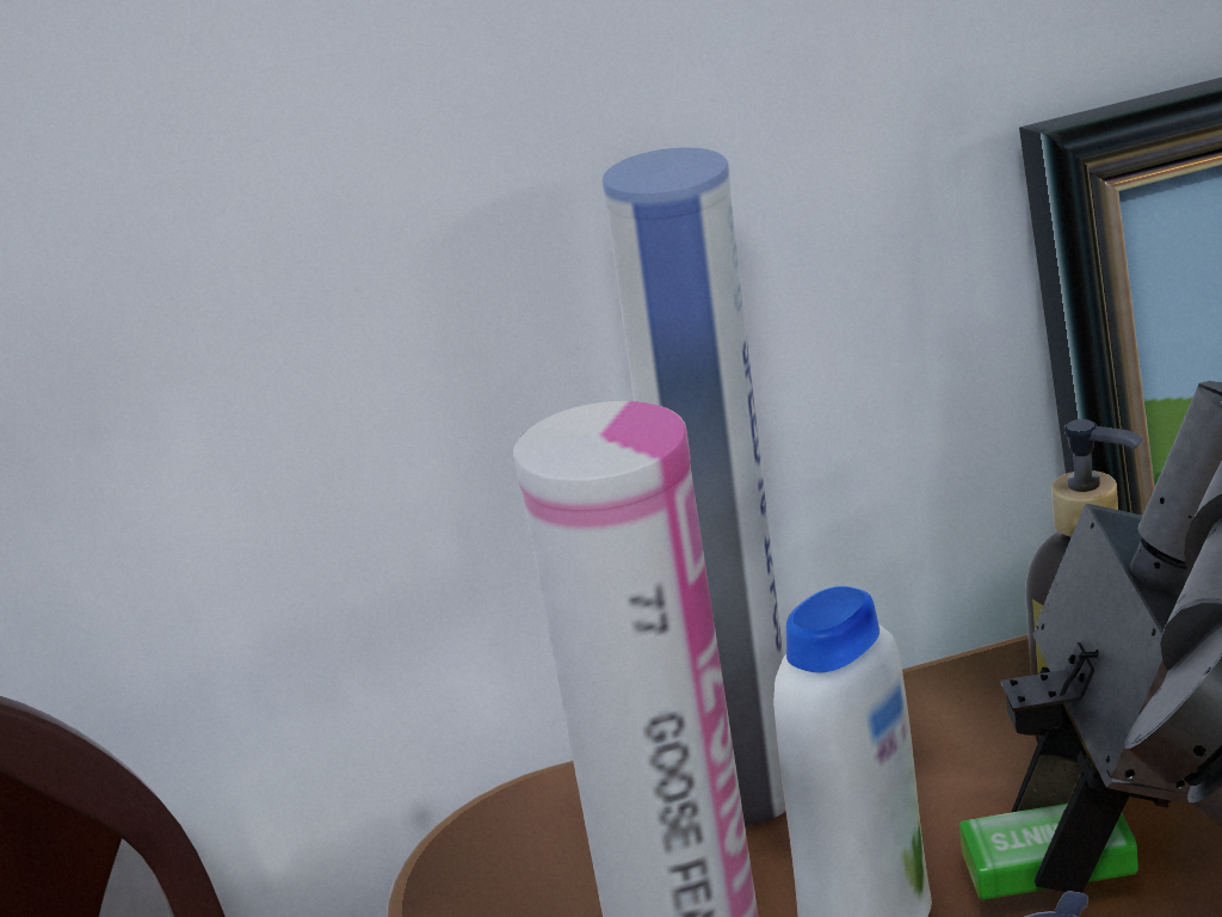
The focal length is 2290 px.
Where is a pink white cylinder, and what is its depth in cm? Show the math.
Pixel: (666, 770)
Opposite edges: (564, 715), (724, 690)
Size in the image = √((724 − 564)² + (715 − 690)²) = 162 px
True size ≈ 7.0 cm
Depth = focal length × true size ÷ size in the image = 2290 × 7.0 ÷ 162 = 99.0 cm
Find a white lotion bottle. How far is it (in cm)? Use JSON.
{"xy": [849, 740], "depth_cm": 115.0}
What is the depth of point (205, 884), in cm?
125.9
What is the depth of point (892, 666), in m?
1.168
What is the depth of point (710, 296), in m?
1.203
